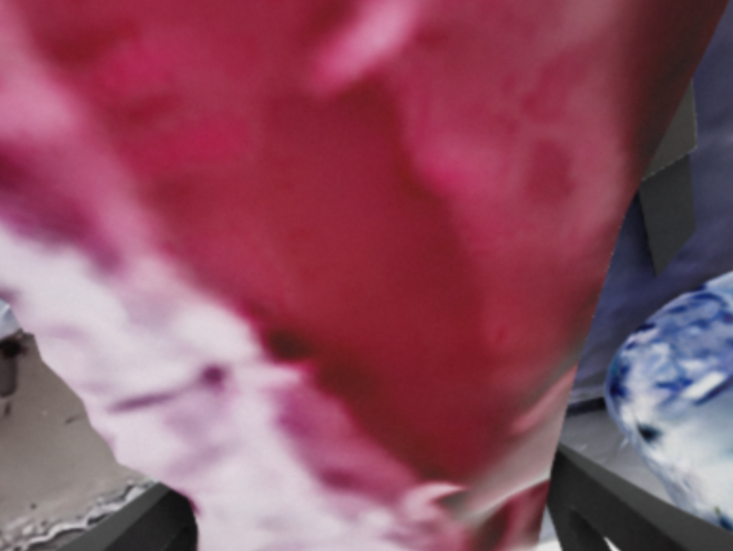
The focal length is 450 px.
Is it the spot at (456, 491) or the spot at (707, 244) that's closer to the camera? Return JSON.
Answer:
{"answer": "spot at (456, 491)"}
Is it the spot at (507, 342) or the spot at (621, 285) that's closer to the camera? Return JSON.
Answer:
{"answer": "spot at (507, 342)"}
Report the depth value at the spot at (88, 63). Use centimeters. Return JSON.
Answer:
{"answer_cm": 3.9}
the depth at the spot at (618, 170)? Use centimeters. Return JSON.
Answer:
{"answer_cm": 4.6}
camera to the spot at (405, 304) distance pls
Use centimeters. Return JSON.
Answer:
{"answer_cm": 5.6}
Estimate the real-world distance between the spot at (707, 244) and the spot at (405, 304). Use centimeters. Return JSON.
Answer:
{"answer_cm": 11.5}
